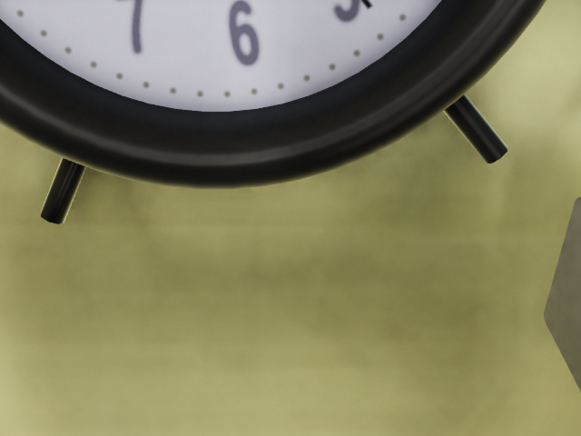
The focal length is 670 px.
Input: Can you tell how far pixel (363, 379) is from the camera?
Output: 0.138 m
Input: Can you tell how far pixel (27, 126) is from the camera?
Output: 0.078 m
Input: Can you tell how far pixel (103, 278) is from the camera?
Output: 0.128 m
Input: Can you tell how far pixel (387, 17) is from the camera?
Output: 0.081 m
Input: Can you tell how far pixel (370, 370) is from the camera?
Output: 0.138 m
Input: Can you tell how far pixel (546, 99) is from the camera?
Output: 0.117 m
